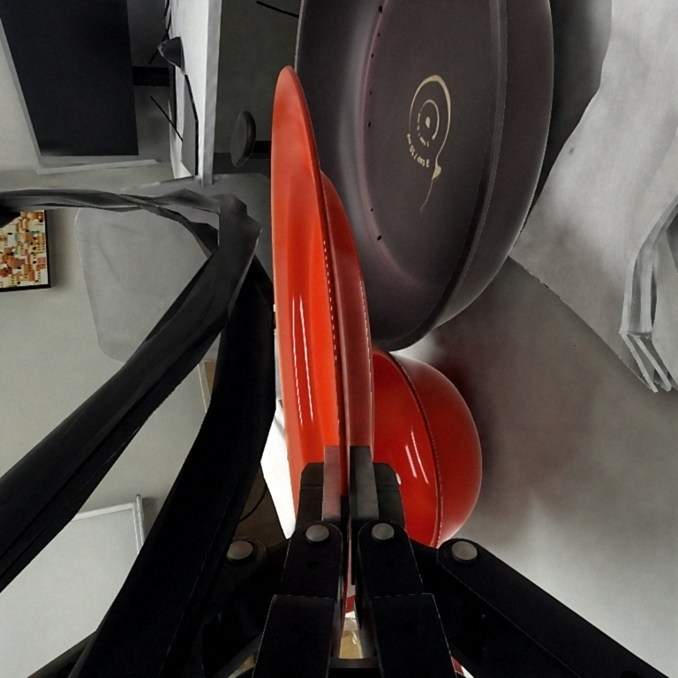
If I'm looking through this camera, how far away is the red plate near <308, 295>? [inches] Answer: 13.4in
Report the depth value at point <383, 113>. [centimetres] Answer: 44.2cm
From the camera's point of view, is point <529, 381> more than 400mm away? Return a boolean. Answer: false
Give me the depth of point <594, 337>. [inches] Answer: 10.6in
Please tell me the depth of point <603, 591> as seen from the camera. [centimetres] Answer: 28.4cm
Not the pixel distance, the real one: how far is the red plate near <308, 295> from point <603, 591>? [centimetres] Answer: 23.4cm
